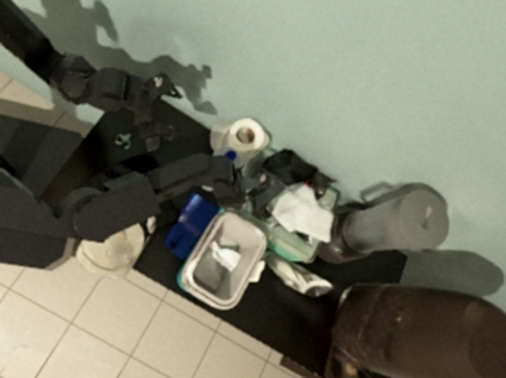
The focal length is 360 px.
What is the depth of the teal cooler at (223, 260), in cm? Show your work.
Real span ≈ 25.2 cm
Endpoints: (201, 299), (247, 221)
Span in the image = √((247 − 201)² + (299 − 221)²) = 91 px
Depth = focal length × real span ÷ span in the image = 360 × 25.2 ÷ 91 = 99.7 cm
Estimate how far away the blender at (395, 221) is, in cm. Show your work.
Real span ≈ 13.0 cm
Endpoints: (394, 199), (397, 248)
Span in the image = √((397 − 394)² + (248 − 199)²) = 49 px
Depth = focal length × real span ÷ span in the image = 360 × 13.0 ÷ 49 = 95.5 cm
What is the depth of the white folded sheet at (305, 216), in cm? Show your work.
Real span ≈ 19.1 cm
Endpoints: (286, 193), (326, 241)
Span in the image = √((326 − 286)² + (241 − 193)²) = 62 px
Depth = focal length × real span ÷ span in the image = 360 × 19.1 ÷ 62 = 110.9 cm
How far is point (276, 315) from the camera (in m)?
1.17
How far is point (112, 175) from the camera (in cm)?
111.0
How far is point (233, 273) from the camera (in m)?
1.07
